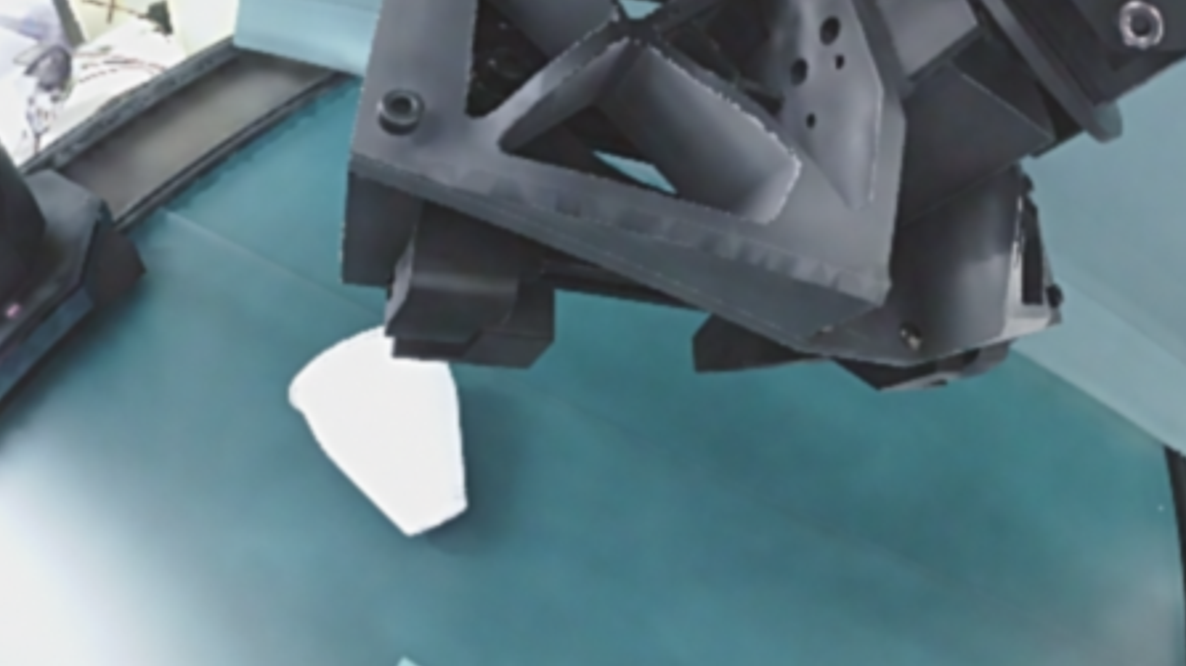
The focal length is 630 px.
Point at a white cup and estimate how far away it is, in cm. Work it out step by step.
Location: (404, 470)
Endpoints: (332, 348), (464, 492)
Span in the image = sqrt((464 - 332)^2 + (492 - 348)^2) = 195 px
True span ≈ 8.4 cm
Depth = focal length * true span / span in the image = 630 * 8.4 / 195 = 27.1 cm
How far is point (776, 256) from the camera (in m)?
0.07
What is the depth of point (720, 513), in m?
0.31
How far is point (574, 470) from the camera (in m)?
0.31
